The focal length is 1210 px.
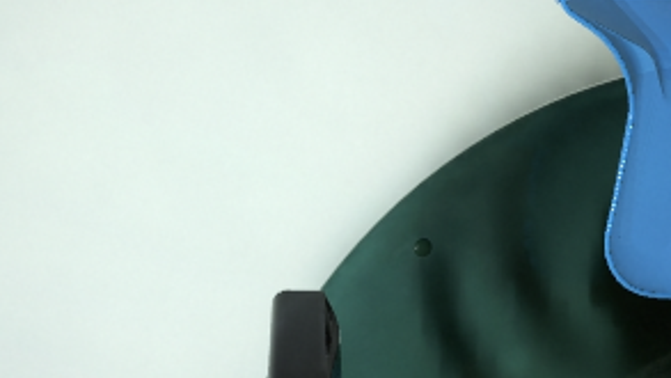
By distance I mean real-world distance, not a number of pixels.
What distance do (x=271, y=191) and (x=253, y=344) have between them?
0.034 metres

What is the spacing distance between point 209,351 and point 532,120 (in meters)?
0.087

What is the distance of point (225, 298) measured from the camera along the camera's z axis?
0.264m

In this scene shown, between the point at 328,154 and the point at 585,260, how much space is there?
0.060 meters

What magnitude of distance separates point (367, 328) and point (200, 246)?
1.58 inches

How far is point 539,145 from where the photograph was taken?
26.7 centimetres

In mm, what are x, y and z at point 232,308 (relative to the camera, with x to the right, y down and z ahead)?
(-22, 26, 264)

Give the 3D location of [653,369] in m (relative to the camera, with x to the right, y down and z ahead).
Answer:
(0.069, 0.039, 0.267)

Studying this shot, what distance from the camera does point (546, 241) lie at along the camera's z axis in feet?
0.871

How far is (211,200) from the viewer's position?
0.261 metres

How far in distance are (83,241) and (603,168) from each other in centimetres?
11.4

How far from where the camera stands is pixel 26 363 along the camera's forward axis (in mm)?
257

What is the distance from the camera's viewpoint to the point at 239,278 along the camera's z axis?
264 mm

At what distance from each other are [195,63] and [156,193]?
29 millimetres

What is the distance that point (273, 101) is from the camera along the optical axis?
0.261m

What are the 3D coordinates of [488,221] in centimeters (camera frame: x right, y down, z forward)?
(3.3, 0.7, 26.5)

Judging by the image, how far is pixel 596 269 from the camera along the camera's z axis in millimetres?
266

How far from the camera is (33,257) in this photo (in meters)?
0.255
